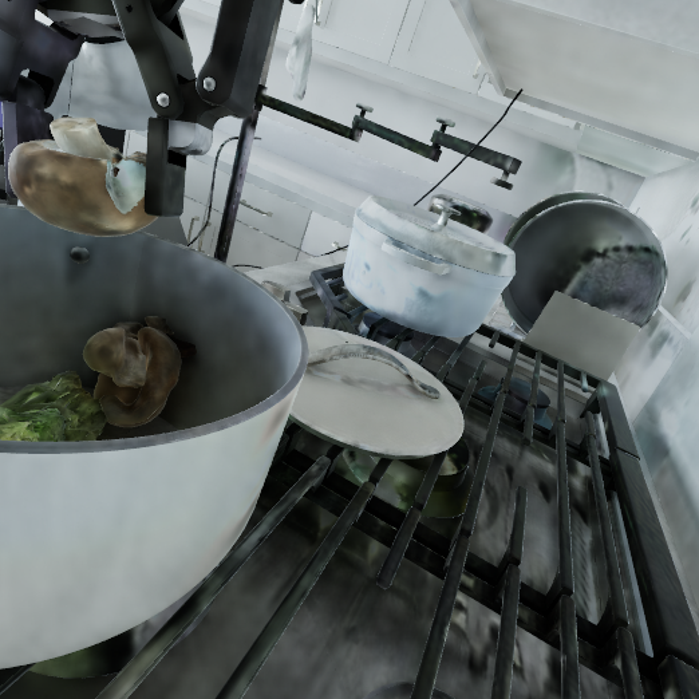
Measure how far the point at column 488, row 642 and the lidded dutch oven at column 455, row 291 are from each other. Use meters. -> 0.386
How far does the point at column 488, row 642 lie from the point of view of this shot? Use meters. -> 0.334
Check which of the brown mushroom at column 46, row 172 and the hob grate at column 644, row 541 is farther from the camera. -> hob grate
